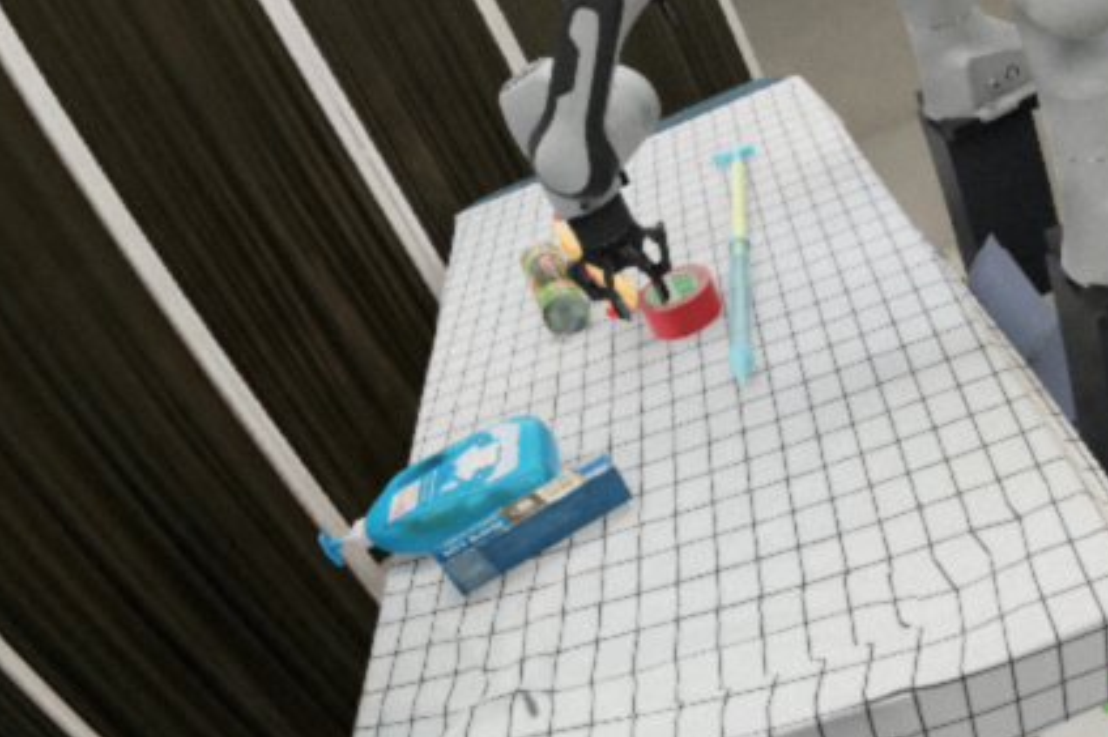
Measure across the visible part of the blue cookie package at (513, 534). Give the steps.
True size: about 20.1 cm
Endpoints: (447, 573), (618, 473)
Size in pixels = sqrt((618 - 447)^2 + (573 - 473)^2) = 198 px
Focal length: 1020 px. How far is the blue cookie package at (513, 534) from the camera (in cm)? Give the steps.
Depth = focal length * true size / size in pixels = 1020 * 20.1 / 198 = 103.5 cm
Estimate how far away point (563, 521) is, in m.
1.018
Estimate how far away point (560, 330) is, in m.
1.381
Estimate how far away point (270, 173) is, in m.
1.810
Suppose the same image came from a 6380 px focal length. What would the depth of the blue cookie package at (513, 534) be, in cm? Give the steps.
Depth = focal length * true size / size in pixels = 6380 * 20.1 / 198 = 647.7 cm
